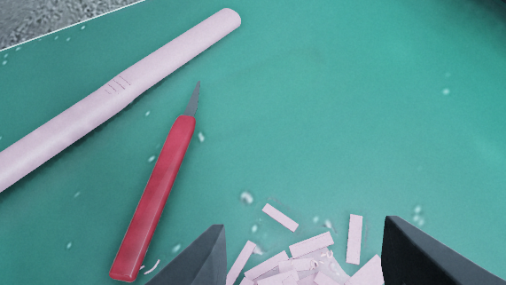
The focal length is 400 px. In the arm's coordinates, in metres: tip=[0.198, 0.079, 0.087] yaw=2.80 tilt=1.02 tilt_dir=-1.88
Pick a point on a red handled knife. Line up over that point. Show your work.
Red handled knife: at (131, 267)
Where the gripper would land: below the image
Offset right in the image ~ -0.100 m
Offset up in the image ~ 0.034 m
Image right, in the arm's axes = (cos(yaw), sin(yaw)) = (cos(2.80), sin(2.80)) = (-0.942, 0.335)
Image up, in the arm's axes = (-sin(yaw), cos(yaw)) = (-0.335, -0.942)
Move = offset right * image right + offset up * image up = -0.100 * (-0.942, 0.335) + 0.034 * (-0.335, -0.942) = (0.083, -0.066) m
Goal = tip + move = (0.198, 0.079) + (0.083, -0.066) = (0.281, 0.013) m
Distance to move = sqrt(0.083**2 + (-0.066)**2) = 0.106 m
Lined up already (within 0.02 m)? 0.106 >= 0.02, so no
